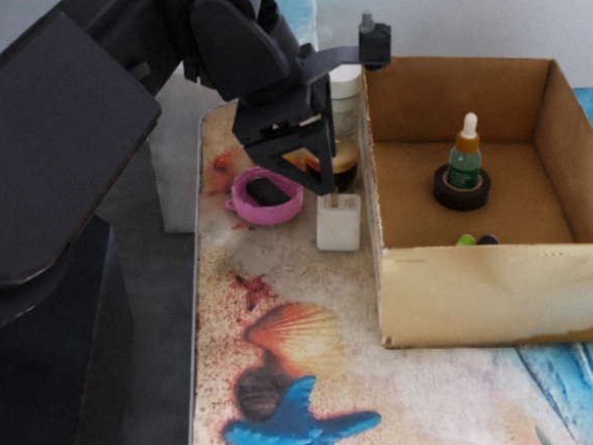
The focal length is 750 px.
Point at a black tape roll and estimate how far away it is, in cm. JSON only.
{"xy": [443, 190], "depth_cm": 74.7}
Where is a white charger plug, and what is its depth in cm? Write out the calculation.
Pixel: (337, 213)
Edges: (338, 194), (338, 250)
Size in pixels = 250 - 194 = 56 px
True size ~ 5.4 cm
Depth = focal length * true size / size in pixels = 750 * 5.4 / 56 = 72.3 cm
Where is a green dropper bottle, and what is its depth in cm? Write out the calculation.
Pixel: (468, 170)
Edges: (448, 166), (479, 170)
Size in pixels = sqrt((479 - 448)**2 + (170 - 166)**2) = 31 px
True size ~ 3.1 cm
Depth = focal length * true size / size in pixels = 750 * 3.1 / 31 = 75.0 cm
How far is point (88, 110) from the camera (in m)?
0.405
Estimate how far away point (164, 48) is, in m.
0.538
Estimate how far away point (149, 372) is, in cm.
113.3
